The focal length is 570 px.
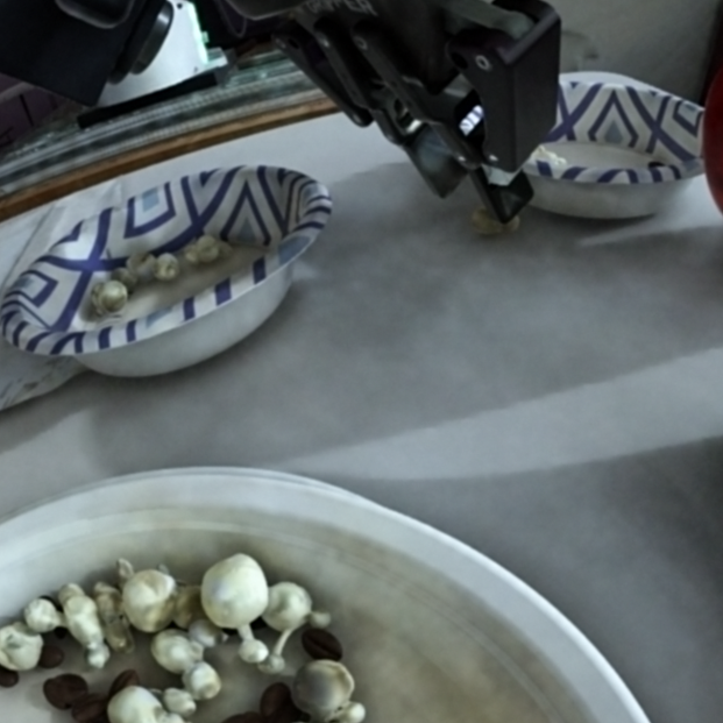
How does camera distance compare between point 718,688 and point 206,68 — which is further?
point 206,68

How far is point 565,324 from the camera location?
0.192m

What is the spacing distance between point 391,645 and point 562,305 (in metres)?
0.137

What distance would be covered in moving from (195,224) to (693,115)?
27.5cm

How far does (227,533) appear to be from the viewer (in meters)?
0.132

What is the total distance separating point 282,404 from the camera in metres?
0.187

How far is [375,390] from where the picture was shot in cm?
18.4

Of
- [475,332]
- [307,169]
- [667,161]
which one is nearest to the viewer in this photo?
[475,332]

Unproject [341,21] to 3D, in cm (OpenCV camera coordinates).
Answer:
(-0.7, -11.6, 16.9)

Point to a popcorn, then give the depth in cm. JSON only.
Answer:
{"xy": [286, 605], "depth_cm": 11.7}

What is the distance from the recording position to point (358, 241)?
0.263 m

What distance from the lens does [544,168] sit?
0.213 metres

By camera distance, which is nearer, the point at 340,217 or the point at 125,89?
the point at 340,217

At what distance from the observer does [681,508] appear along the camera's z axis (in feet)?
0.420

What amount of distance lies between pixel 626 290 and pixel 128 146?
0.539 meters

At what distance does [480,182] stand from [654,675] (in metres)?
0.178

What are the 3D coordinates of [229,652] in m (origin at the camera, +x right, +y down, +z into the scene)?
(-0.031, 0.070, 0.120)

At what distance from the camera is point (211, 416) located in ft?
0.619
